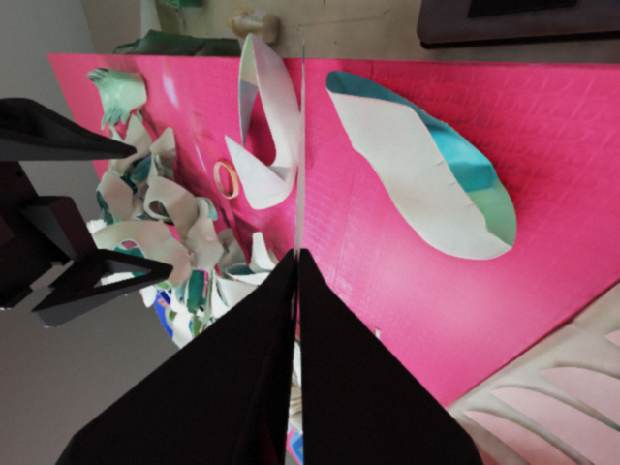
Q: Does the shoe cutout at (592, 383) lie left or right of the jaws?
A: Right.
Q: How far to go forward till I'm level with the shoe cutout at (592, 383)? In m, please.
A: 0.034 m.
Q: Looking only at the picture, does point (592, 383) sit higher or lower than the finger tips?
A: Lower.
